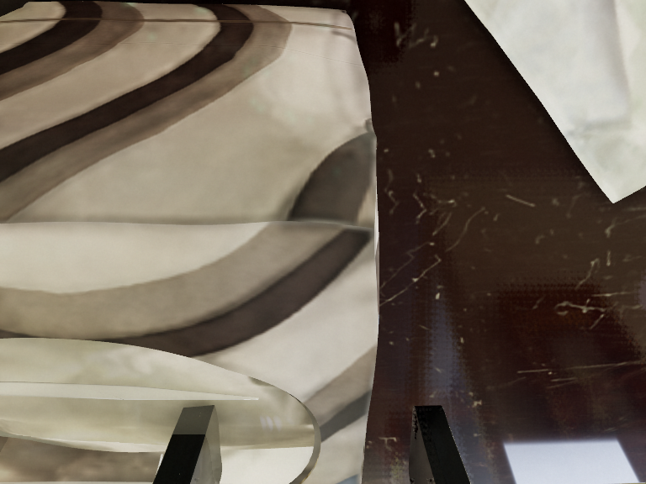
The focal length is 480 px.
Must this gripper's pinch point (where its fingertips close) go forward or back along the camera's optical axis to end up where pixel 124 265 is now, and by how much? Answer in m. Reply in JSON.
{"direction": "back", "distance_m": 0.047}

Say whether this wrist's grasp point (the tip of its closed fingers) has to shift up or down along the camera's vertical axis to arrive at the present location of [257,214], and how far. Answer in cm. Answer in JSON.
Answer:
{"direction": "up", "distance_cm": 5.0}

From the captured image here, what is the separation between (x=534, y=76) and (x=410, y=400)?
8.39 inches

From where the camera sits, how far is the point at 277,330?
78mm

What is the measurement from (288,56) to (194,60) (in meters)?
0.02

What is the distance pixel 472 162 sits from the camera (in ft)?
0.68

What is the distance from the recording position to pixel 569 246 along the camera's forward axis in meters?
0.23

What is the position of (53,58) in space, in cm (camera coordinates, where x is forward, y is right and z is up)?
(11.2, -6.3, 4.3)

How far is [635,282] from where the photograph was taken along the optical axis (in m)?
0.25

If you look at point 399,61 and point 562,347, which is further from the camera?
point 562,347

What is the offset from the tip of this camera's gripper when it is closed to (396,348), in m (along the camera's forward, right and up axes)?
(0.163, 0.045, -0.016)

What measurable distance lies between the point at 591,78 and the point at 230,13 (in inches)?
5.28

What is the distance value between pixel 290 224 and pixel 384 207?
0.16 meters

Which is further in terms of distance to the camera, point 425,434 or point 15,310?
point 425,434

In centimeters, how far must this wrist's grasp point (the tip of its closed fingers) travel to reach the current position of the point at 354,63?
9.5

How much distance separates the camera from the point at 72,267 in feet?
0.23

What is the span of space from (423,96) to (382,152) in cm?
2.8

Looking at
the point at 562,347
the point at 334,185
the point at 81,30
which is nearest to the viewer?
the point at 334,185

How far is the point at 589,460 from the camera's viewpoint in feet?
1.16

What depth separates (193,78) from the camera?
103 mm

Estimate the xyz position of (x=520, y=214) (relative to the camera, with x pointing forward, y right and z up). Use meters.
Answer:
(0.223, 0.092, 0.013)

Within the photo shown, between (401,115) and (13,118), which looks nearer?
(13,118)

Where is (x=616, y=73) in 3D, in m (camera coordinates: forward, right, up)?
(0.180, 0.111, 0.064)

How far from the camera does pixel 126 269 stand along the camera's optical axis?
0.07 m

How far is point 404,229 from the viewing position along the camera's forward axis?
228 mm

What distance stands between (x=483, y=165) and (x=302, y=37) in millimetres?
108

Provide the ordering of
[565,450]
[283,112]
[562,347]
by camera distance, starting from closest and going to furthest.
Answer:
[283,112] → [562,347] → [565,450]
